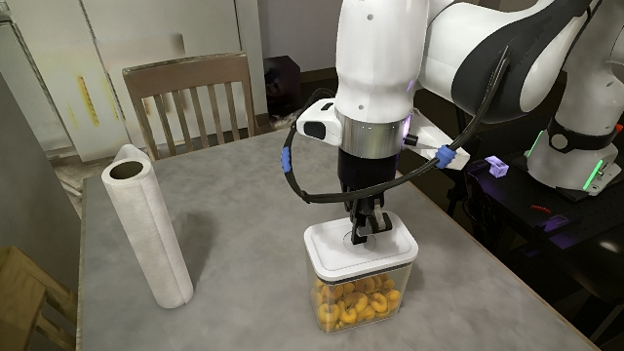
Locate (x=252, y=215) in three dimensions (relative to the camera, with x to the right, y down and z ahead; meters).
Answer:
(-0.137, 0.092, 0.833)

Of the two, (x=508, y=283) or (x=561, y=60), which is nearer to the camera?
(x=561, y=60)

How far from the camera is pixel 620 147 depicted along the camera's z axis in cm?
106.0

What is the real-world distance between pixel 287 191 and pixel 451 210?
0.458 m

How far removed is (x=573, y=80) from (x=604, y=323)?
77.7cm

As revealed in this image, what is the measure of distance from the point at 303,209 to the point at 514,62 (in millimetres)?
596

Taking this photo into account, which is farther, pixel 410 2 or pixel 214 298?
pixel 214 298

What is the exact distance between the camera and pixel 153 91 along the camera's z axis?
1.260 m

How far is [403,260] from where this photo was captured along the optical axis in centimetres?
52.3

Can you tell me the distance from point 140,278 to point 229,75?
0.847m

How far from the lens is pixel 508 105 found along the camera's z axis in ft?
1.094

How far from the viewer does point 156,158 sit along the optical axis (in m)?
1.342

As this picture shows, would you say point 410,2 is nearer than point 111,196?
Yes

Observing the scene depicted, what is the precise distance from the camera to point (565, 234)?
77.0 cm

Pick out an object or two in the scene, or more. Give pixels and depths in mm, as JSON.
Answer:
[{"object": "white lid", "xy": [400, 247], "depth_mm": 543}, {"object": "white paper towel roll", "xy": [145, 231], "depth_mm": 533}, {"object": "chair", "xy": [228, 65], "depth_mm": 1319}, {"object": "clear storage container", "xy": [383, 303], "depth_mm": 587}]

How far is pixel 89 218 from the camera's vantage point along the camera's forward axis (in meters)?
0.832

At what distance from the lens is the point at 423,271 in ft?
2.307

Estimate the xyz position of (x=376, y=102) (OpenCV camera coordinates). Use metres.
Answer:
(0.066, -0.074, 0.370)
